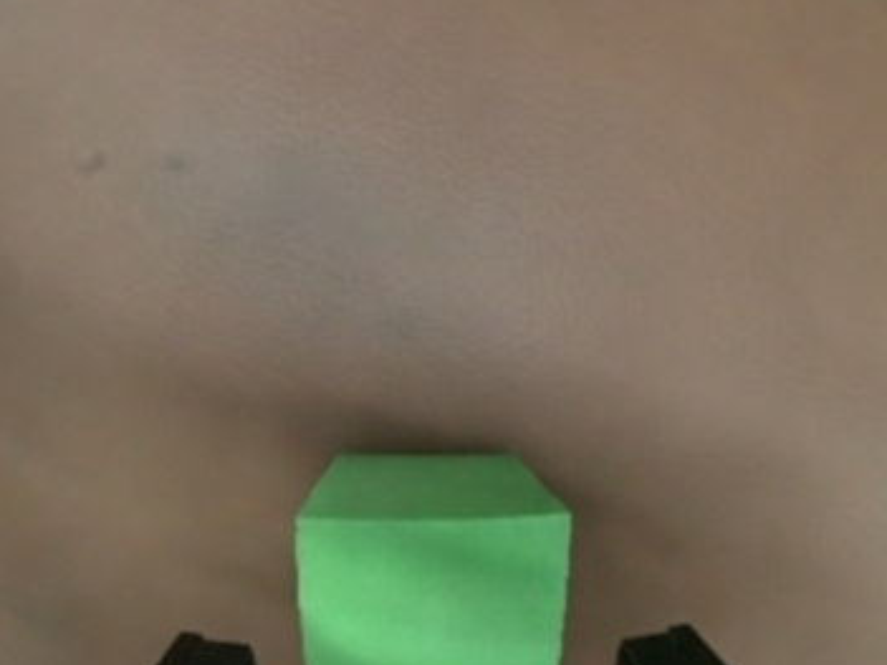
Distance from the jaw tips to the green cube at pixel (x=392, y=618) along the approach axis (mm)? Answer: about 12 mm
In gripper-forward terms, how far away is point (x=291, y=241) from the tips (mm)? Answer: about 73 mm
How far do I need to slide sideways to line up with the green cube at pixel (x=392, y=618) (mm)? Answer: 9 mm to the left
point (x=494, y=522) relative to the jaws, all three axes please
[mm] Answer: 12 mm to the right, 28 mm up, 11 mm forward
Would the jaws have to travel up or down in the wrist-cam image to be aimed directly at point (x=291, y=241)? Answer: up
